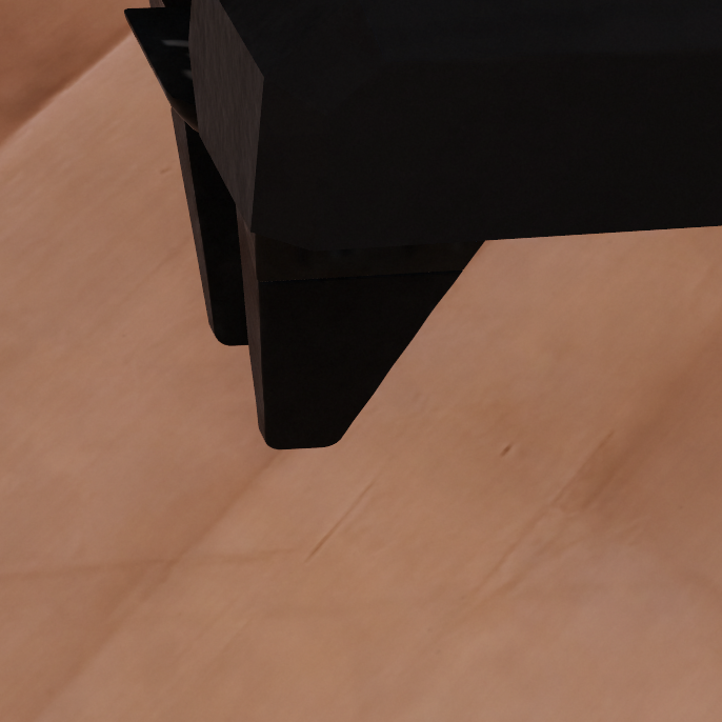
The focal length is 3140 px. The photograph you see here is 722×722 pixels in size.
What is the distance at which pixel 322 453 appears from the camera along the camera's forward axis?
566 millimetres

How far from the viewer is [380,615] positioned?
53.9 cm

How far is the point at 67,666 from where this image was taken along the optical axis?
526 millimetres

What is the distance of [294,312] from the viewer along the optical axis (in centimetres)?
41.4

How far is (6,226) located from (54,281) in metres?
0.018

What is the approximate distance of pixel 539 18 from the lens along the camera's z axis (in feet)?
1.074

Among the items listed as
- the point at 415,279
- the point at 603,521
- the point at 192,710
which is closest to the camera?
the point at 415,279

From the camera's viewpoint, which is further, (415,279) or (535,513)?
(535,513)

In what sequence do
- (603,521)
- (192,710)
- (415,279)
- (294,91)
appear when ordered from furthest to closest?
(603,521), (192,710), (415,279), (294,91)

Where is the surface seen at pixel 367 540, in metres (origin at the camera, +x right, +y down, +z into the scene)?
(0.001, 0.031, 0.551)

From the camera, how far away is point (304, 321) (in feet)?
1.366

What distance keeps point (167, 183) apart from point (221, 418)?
0.214ft

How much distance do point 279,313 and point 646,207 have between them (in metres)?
0.085

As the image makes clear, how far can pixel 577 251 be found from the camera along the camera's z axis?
2.000 feet

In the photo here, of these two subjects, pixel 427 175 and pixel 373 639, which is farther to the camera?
pixel 373 639

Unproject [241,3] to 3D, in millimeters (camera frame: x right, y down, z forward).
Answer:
(-13, -38, 336)

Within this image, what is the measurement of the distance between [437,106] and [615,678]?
0.224 meters

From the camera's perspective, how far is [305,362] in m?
0.422

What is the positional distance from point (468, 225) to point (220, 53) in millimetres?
33

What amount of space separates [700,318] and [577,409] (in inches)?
1.42

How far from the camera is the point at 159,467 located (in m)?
0.560

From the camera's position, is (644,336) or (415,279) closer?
(415,279)

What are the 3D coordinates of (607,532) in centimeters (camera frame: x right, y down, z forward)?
(4.4, 3.0, 55.7)
